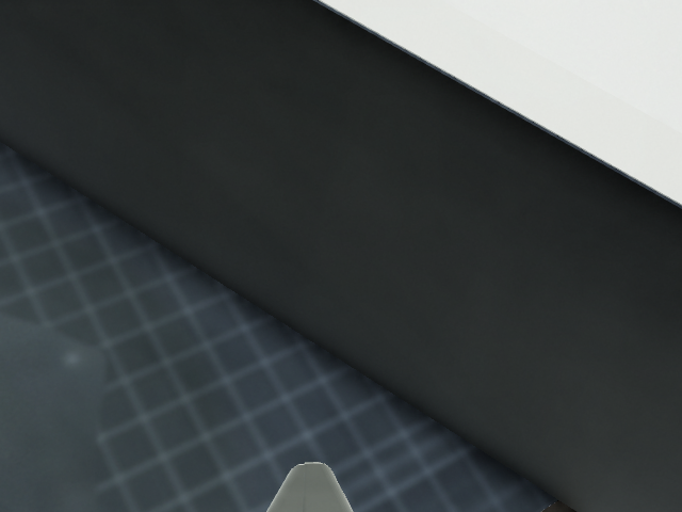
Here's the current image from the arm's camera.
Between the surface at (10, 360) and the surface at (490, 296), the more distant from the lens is the surface at (10, 360).
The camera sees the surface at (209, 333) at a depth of 0.202 m.
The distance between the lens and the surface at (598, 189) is 0.125 m.
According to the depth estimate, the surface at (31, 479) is 0.178 m from the camera.
